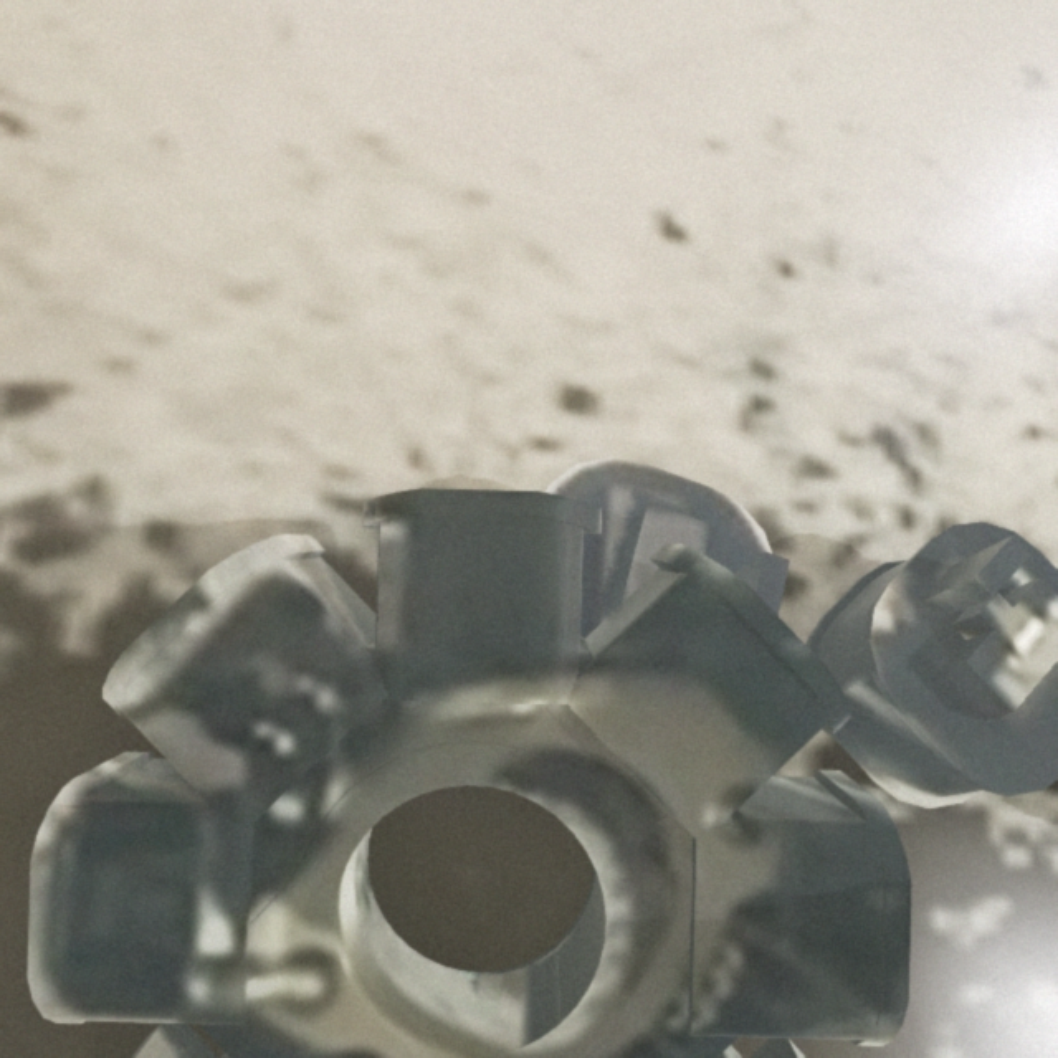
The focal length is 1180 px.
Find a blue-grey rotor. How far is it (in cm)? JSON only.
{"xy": [266, 663], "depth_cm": 10.5}
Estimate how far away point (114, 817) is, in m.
0.105
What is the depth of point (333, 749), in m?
0.107
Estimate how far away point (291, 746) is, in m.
0.105
